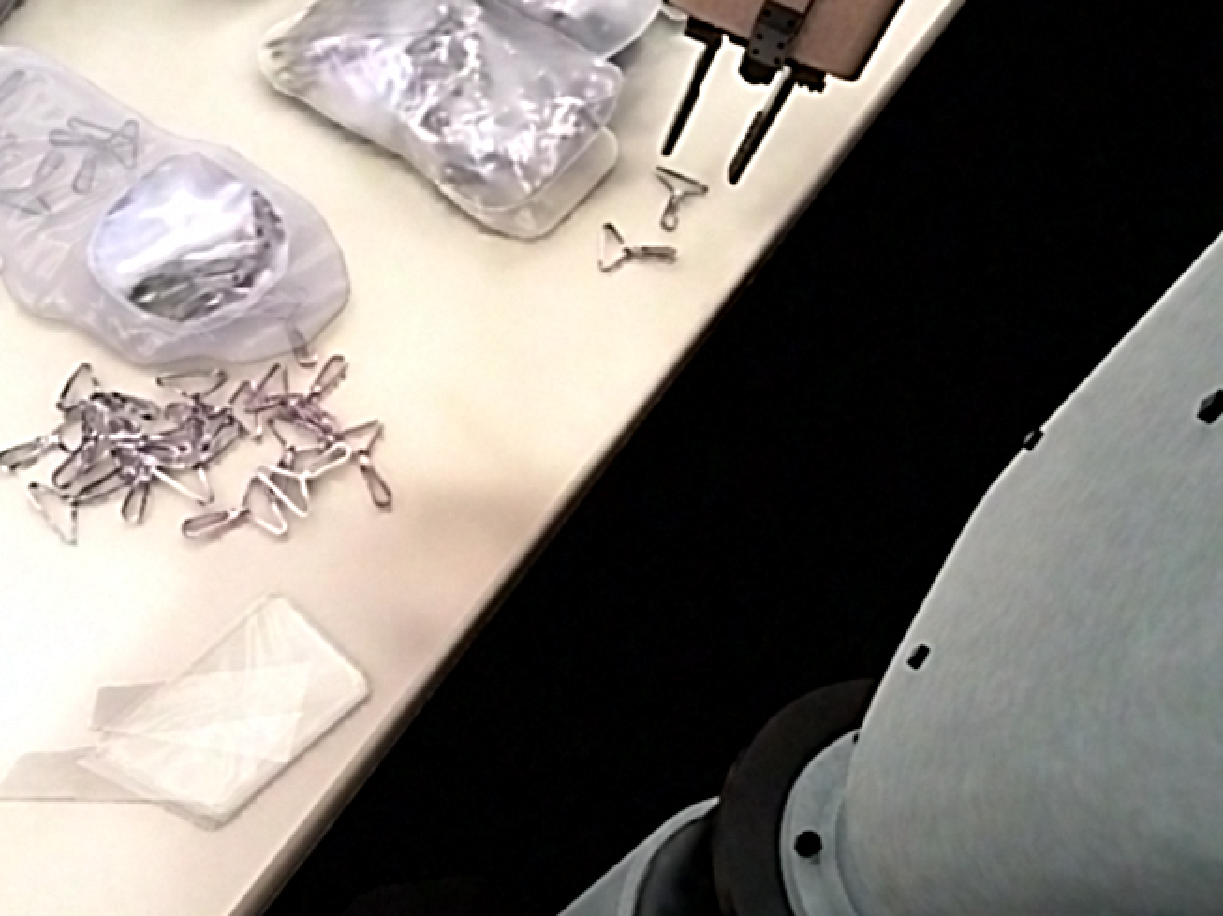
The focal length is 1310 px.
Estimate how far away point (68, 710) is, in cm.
75.2
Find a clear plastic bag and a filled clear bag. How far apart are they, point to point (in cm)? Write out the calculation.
Clear plastic bag: at (257, 718), depth: about 76.2 cm
Filled clear bag: at (514, 171), depth: about 96.6 cm
Offset in the image plane: about 40.8 cm
Depth offset = 96.6 - 76.2 = 20.4 cm
Distance = sqrt(offset in the image plane^2 + depth offset^2) = sqrt(40.8^2 + 20.4^2) = 45.6 cm
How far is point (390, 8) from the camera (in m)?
1.000
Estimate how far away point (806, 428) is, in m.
1.966
